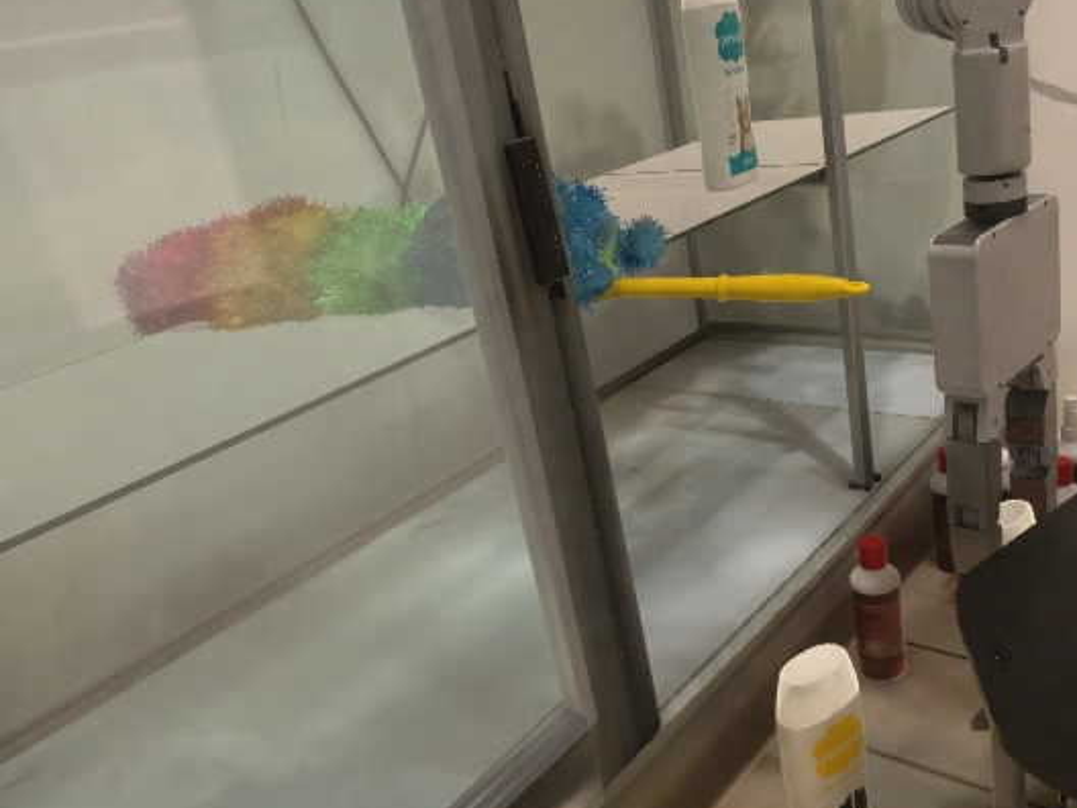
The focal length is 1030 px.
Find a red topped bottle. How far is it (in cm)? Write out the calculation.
Location: (876, 662)
Opposite edges: (854, 625), (903, 621)
Span in the image = √((903 − 854)² + (625 − 621)²) = 49 px
Physical span ≈ 4.7 cm
Distance = focal length × physical span / span in the image = 1030 × 4.7 / 49 = 98.8 cm
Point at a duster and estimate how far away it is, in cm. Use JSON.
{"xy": [606, 245], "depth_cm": 73.6}
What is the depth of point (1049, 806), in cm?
84.1
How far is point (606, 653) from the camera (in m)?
0.750
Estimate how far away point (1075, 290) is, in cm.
140.3
